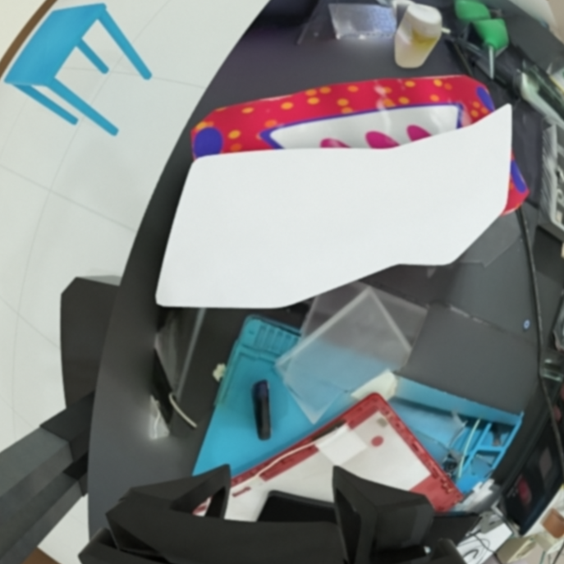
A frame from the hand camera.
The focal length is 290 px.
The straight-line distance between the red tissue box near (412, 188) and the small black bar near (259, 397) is 17.3 centimeters.
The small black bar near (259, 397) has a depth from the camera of 20.4 centimeters.
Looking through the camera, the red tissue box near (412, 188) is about 10.5 centimeters away.
